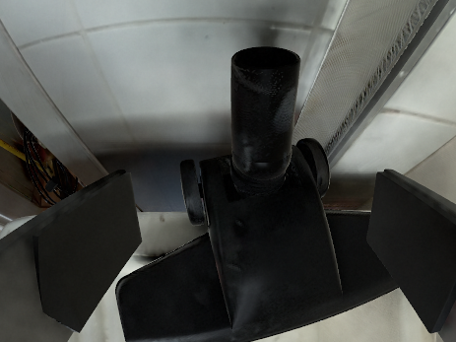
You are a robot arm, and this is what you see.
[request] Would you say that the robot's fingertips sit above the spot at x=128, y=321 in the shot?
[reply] Yes.
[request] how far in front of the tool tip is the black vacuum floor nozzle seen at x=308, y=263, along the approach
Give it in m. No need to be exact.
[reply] 0.06m or so.
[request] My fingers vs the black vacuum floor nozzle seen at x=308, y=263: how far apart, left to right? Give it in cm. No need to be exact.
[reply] Approximately 4cm to the right.
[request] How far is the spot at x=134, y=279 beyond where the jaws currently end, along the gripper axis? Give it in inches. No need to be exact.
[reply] The spot at x=134, y=279: 2in.
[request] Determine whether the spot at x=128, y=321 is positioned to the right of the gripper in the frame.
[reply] no
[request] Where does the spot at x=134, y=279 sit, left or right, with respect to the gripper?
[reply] It's left for the spot at x=134, y=279.
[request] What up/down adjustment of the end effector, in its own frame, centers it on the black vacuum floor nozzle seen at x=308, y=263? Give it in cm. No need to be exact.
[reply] Move 7cm down.
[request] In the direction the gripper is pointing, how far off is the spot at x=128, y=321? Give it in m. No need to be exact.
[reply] I'd say 0.04m.
